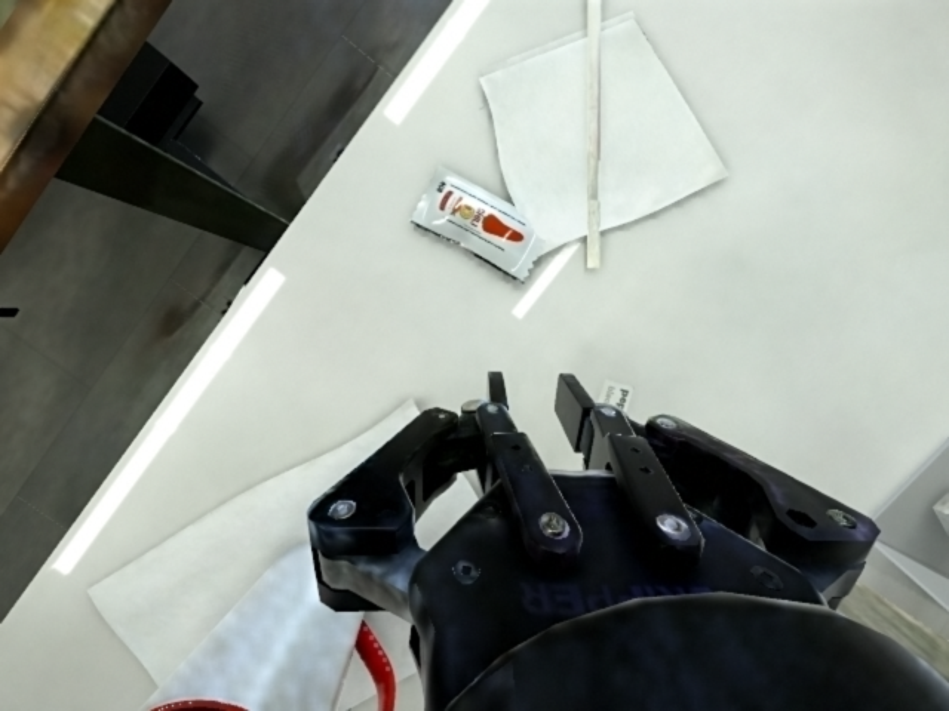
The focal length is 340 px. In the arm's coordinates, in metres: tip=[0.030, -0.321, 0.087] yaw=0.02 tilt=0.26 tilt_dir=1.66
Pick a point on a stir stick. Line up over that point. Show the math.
Stir stick: pixel (595, 184)
Spot straight below the gripper: (511, 371)
Offset right in the picture ≈ 0.050 m
Offset up in the picture ≈ 0.129 m
Picture right, in the arm's axes = (cos(yaw), sin(yaw)) = (cos(0.02), sin(0.02)) = (1.000, 0.020)
Picture up, in the arm's axes = (-sin(yaw), cos(yaw)) = (-0.020, 1.000)
Move = offset right × picture right + offset up × picture up = 0.050 × (1.000, 0.020) + 0.129 × (-0.020, 1.000) = (0.047, 0.130) m
Goal = tip + move = (0.030, -0.321) + (0.047, 0.130) = (0.077, -0.191) m
Length of the move = √(0.047² + 0.130²) = 0.138 m
Lined up before the move (within 0.02 m)? 0.138 ≥ 0.02, so no
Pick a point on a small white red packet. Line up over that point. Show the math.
Small white red packet: pixel (461, 215)
Spot straight below the gripper: (511, 371)
Offset right in the picture ≈ -0.039 m
Offset up in the picture ≈ 0.105 m
Picture right, in the arm's axes = (cos(yaw), sin(yaw)) = (cos(0.02), sin(0.02)) = (1.000, 0.020)
Picture up, in the arm's axes = (-sin(yaw), cos(yaw)) = (-0.020, 1.000)
Move = offset right × picture right + offset up × picture up = -0.039 × (1.000, 0.020) + 0.105 × (-0.020, 1.000) = (-0.041, 0.104) m
Goal = tip + move = (0.030, -0.321) + (-0.041, 0.104) = (-0.011, -0.217) m
Length of the move = √((-0.041)² + 0.104²) = 0.112 m
Lined up before the move (within 0.02 m)? 0.112 ≥ 0.02, so no
